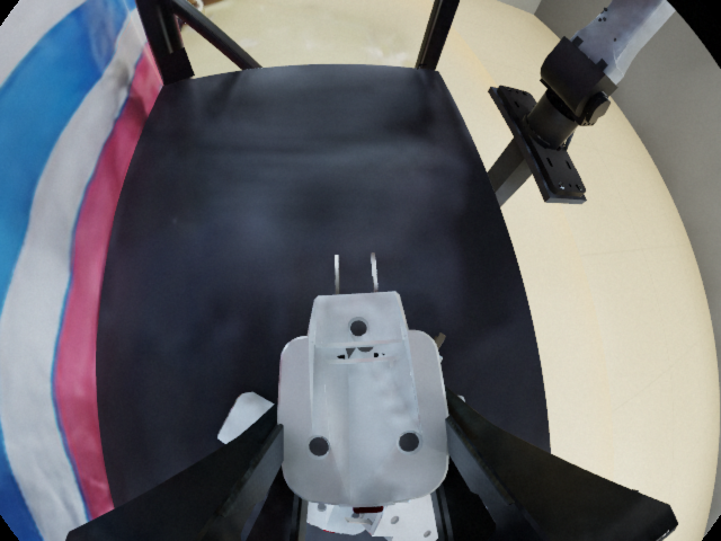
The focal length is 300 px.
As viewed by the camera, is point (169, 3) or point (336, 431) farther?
point (169, 3)

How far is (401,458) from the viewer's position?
2.40 inches

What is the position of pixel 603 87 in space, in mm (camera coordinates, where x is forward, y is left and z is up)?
(206, -264, 199)

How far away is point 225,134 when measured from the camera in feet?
0.914

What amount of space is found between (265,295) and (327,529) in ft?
0.577

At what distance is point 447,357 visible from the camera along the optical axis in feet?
0.756

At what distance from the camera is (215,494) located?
0.036m

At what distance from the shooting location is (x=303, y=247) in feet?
0.809

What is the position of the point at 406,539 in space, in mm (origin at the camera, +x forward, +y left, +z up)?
(131, -28, -165)

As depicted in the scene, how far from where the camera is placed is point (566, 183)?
0.309 metres

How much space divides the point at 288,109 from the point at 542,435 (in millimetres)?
428

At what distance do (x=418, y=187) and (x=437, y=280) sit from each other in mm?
95

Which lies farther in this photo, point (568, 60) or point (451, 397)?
point (568, 60)

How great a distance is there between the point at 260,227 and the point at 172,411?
0.173 m

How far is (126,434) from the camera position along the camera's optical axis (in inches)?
6.71

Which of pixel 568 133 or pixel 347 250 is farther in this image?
pixel 568 133

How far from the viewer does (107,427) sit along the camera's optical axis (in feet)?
0.551

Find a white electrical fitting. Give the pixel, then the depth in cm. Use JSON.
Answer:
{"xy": [361, 446], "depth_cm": 6.5}
